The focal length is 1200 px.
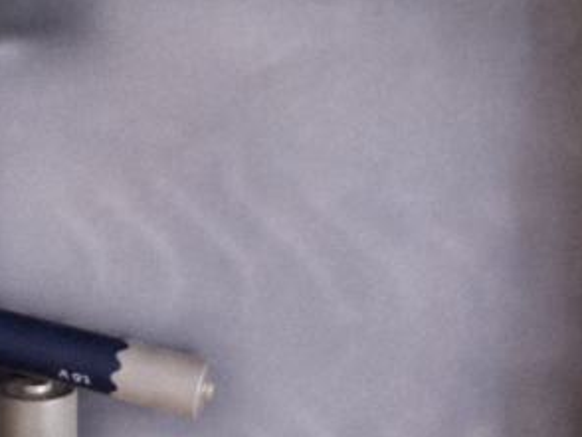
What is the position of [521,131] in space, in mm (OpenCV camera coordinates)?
(36, -14, 192)

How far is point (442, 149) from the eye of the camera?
0.19m

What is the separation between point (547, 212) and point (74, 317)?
0.270ft

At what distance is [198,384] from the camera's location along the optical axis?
0.648 ft

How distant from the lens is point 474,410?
20.1 centimetres

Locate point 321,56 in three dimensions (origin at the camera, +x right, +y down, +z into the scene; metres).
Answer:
(0.005, -0.026, 0.195)

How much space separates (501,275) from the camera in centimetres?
19.6

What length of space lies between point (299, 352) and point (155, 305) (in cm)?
2.6

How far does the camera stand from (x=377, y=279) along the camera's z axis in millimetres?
200

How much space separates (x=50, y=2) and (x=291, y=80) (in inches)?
1.69

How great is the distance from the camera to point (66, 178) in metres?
0.20

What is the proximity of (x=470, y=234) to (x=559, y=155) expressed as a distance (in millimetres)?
18

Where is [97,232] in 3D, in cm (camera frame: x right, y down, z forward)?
(-3.3, 0.2, 20.6)

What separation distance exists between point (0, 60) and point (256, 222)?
5.2cm

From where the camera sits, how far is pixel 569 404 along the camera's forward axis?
198 millimetres

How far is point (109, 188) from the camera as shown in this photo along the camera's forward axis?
0.20 meters

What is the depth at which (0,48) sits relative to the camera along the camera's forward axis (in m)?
0.20

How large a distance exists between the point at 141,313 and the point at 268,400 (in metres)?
0.03
